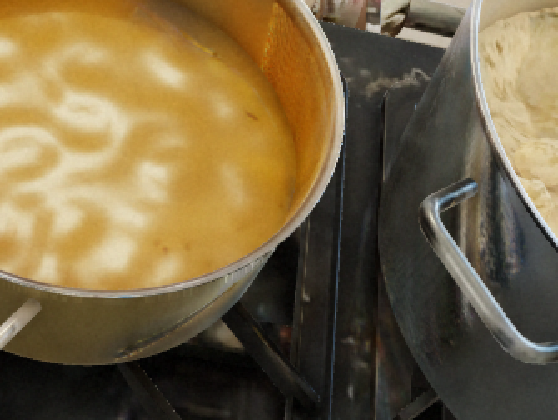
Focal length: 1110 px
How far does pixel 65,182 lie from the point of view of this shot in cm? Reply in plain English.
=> Measured from the camera, pixel 65,182 is 59.6 centimetres away.
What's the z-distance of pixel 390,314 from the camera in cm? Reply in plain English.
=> From the viewpoint of this photo, pixel 390,314 is 68.6 centimetres away.
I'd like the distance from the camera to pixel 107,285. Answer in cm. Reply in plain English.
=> From where the picture was taken, pixel 107,285 is about 56.9 centimetres away.
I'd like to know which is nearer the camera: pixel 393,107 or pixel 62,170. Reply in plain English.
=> Of pixel 393,107 and pixel 62,170, the camera is closer to pixel 62,170.
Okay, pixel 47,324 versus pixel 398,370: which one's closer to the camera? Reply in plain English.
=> Comparing pixel 47,324 and pixel 398,370, the smaller distance from the camera belongs to pixel 47,324.
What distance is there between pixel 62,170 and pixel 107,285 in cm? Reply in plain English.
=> The distance of pixel 62,170 from pixel 107,285 is about 7.3 centimetres.
